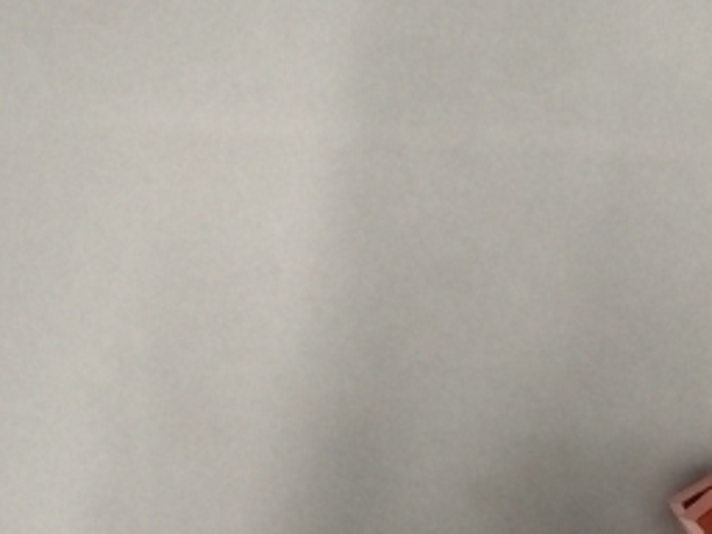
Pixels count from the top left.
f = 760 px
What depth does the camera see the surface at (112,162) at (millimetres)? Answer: 312 mm
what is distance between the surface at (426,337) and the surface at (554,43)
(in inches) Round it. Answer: 5 in
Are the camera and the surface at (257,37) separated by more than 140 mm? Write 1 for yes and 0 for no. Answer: 1
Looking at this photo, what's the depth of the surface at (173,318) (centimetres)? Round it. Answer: 29 cm
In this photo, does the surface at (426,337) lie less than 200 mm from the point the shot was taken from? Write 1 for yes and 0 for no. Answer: 0
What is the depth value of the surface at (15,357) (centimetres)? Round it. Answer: 30 cm
